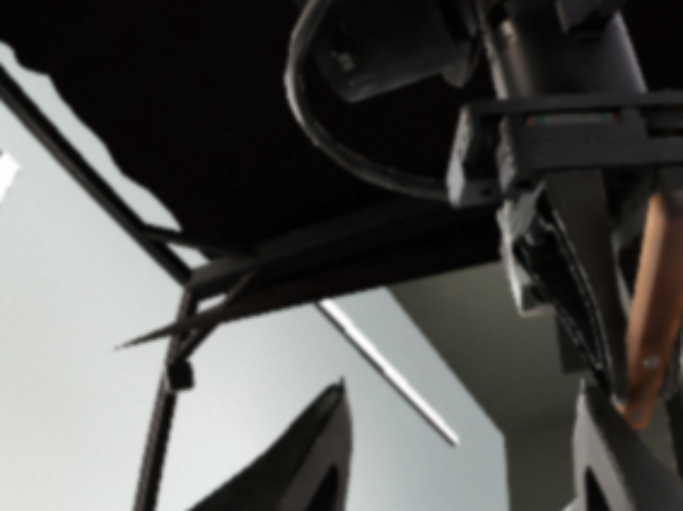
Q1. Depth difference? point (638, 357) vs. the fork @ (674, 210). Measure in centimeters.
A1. 3.1 centimetres

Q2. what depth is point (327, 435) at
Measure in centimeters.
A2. 12.5 centimetres

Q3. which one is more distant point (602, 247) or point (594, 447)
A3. point (602, 247)

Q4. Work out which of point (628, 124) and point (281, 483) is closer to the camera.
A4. point (281, 483)

